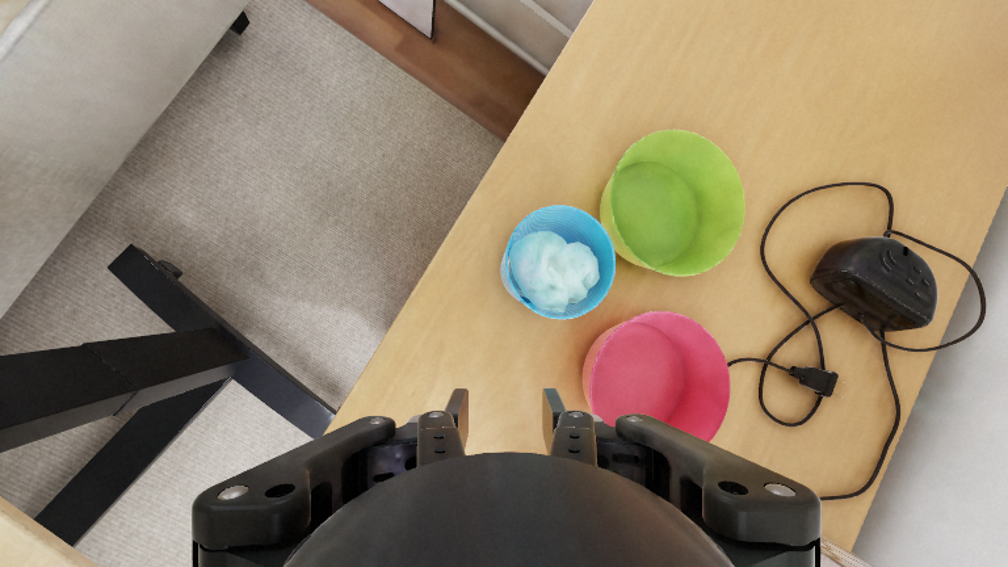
How wide is the green bowl at (662, 204), for grasping purposes? (Unit: centimeters) 11.7 centimetres
How far back from the lens is the black cable at (826, 381)? (Unit: centimeters) 36.6 centimetres
Tell me the distance between the camera and the green bowl at (662, 204). (Unit: centimeters) 36.6 centimetres
